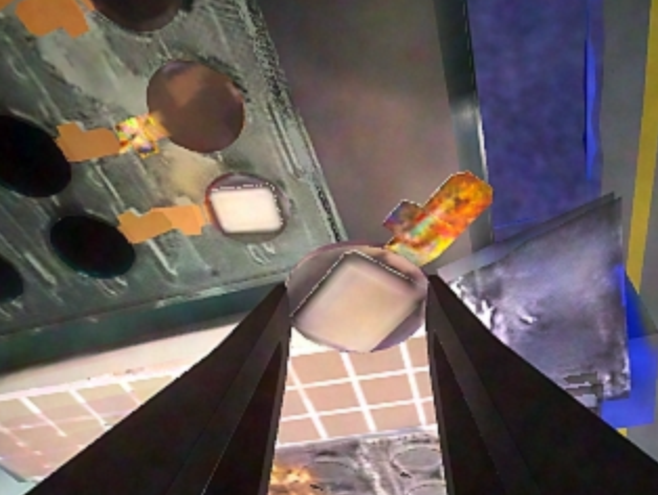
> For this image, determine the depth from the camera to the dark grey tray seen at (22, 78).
From where the picture was taken, the dark grey tray seen at (22, 78) is about 17.5 centimetres away.
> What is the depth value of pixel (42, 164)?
Pixel (42, 164) is at a depth of 20.1 centimetres.
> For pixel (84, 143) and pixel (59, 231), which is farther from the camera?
Of pixel (84, 143) and pixel (59, 231), the more remote from the camera is pixel (59, 231).
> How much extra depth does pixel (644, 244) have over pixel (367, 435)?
The camera's distance to pixel (644, 244) is greater than its distance to pixel (367, 435) by 76.8 centimetres.
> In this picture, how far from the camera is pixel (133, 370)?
The estimated depth of pixel (133, 370) from the camera is 25.7 centimetres.
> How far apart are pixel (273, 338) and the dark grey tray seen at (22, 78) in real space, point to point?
Measured point to point, pixel (273, 338) and the dark grey tray seen at (22, 78) are 16.4 centimetres apart.
